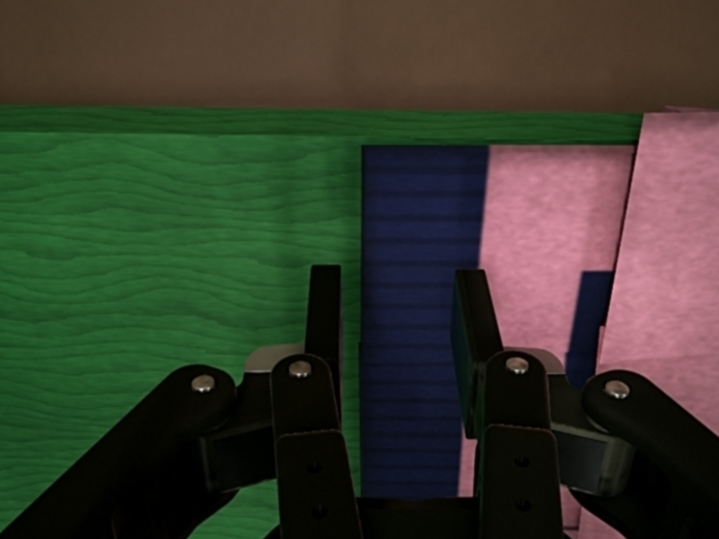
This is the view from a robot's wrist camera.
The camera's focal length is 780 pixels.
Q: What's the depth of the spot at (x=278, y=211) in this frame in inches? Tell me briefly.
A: Along the camera's viewing axis, the spot at (x=278, y=211) is 8.3 in out.
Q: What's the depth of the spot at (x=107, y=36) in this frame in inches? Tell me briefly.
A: Along the camera's viewing axis, the spot at (x=107, y=36) is 10.4 in out.
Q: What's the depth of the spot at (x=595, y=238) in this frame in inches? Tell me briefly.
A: Along the camera's viewing axis, the spot at (x=595, y=238) is 8.3 in out.
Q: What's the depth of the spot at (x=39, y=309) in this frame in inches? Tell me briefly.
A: Along the camera's viewing axis, the spot at (x=39, y=309) is 9.0 in out.
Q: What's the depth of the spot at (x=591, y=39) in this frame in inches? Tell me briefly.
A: Along the camera's viewing axis, the spot at (x=591, y=39) is 10.4 in out.
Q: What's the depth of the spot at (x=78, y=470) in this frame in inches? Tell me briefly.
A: Along the camera's viewing axis, the spot at (x=78, y=470) is 5.0 in out.
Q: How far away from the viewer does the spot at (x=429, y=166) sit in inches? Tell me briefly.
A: Seen from the camera, the spot at (x=429, y=166) lies at a depth of 7.8 in.
